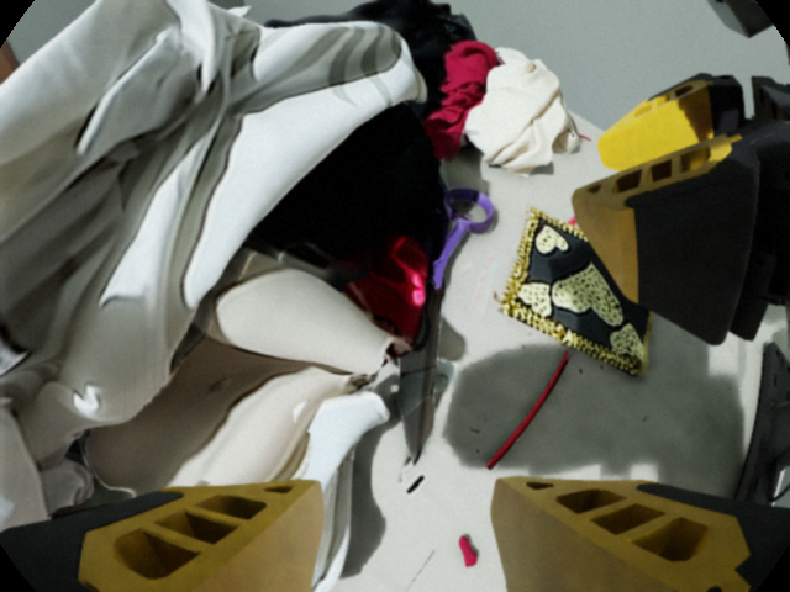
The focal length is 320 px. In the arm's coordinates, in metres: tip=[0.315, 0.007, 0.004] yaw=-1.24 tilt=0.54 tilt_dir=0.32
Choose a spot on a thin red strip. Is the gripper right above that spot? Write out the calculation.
Thin red strip: at (520, 429)
Going straight down, the gripper lands at: (399, 467)
Error right in the image ≈ 0.068 m
Error up in the image ≈ 0.018 m
Image right, in the arm's axes = (cos(yaw), sin(yaw)) = (cos(-1.24), sin(-1.24)) = (0.325, -0.946)
Image up, in the arm's axes = (-sin(yaw), cos(yaw)) = (0.946, 0.325)
Move = error right × image right + error up × image up = 0.068 × (0.325, -0.946) + 0.018 × (0.946, 0.325) = (0.039, -0.058) m
Target = tip + move = (0.315, 0.007) + (0.039, -0.058) = (0.354, -0.051) m
Distance to move = √(0.039² + (-0.058)²) = 0.070 m
Lined up (within 0.02 m)? 0.070 ≥ 0.02, so no
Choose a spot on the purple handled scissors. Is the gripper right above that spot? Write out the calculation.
Purple handled scissors: at (419, 391)
Going straight down, the gripper lands at: (399, 467)
Error right in the image ≈ 0.011 m
Error up in the image ≈ 0.043 m
Image right, in the arm's axes = (cos(yaw), sin(yaw)) = (cos(-1.24), sin(-1.24)) = (0.325, -0.946)
Image up, in the arm's axes = (-sin(yaw), cos(yaw)) = (0.946, 0.325)
Move = error right × image right + error up × image up = 0.011 × (0.325, -0.946) + 0.043 × (0.946, 0.325) = (0.044, 0.004) m
Target = tip + move = (0.315, 0.007) + (0.044, 0.004) = (0.359, 0.011) m
Distance to move = √(0.044² + 0.004²) = 0.044 m
Lined up (within 0.02 m)? 0.044 ≥ 0.02, so no
